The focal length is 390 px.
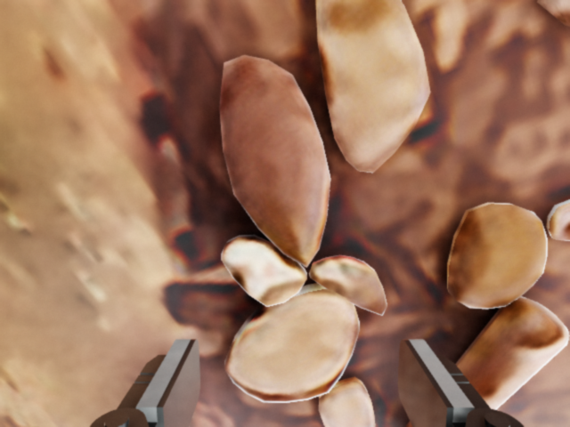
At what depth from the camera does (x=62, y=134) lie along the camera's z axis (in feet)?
0.38

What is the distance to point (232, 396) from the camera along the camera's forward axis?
162 millimetres

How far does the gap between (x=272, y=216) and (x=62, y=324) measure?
96mm

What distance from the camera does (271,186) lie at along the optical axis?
0.11 metres

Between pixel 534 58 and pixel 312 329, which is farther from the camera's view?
pixel 312 329

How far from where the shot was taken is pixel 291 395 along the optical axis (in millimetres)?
146

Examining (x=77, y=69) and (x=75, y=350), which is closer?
(x=77, y=69)

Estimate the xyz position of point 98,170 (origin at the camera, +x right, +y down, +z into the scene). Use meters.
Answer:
(-0.058, -0.014, 0.121)

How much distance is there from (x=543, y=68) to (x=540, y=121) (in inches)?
0.59

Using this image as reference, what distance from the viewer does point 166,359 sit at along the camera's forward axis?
0.375ft

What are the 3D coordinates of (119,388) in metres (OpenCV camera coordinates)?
(-0.069, 0.073, 0.161)

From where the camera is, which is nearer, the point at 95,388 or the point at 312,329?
the point at 312,329

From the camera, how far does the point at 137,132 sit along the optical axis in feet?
0.38

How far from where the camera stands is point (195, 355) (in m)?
0.13

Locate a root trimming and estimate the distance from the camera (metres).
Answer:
(280, 335), 0.133 metres

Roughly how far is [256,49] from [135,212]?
64mm

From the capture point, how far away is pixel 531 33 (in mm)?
104
